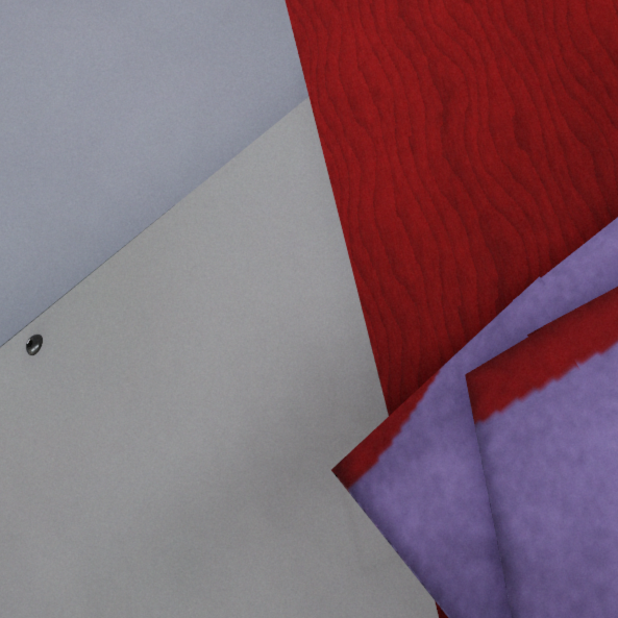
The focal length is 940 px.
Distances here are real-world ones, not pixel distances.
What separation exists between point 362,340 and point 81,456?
7.35 inches

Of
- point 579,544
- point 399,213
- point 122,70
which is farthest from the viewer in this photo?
point 122,70

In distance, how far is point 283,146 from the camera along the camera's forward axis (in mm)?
499

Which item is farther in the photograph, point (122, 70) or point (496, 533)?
point (122, 70)

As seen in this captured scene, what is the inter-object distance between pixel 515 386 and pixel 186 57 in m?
0.31

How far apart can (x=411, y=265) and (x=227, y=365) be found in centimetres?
21.2

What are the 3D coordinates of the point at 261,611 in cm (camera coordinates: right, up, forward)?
(-2.0, -12.6, 39.2)

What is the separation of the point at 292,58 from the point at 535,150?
0.25 metres

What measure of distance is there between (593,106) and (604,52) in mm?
17

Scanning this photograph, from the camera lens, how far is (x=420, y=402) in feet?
0.76

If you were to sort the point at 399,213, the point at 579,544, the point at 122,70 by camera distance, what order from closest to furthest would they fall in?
the point at 579,544, the point at 399,213, the point at 122,70

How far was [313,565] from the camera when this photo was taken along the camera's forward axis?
384 millimetres

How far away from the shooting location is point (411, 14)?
308 millimetres

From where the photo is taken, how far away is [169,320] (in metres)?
0.51

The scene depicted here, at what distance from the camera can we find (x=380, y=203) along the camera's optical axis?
28.4cm

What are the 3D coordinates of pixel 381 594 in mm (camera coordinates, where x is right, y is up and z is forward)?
(28, -109, 357)

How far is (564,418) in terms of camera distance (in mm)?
197

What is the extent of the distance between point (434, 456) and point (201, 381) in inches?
10.33

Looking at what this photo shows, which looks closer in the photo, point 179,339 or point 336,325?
point 336,325

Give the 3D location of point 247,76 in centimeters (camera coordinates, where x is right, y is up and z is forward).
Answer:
(-3.1, 11.8, 48.4)

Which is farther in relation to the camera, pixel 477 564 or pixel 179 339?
pixel 179 339

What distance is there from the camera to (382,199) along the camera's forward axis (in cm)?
28.4

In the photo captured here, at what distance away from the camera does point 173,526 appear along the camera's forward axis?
0.45m
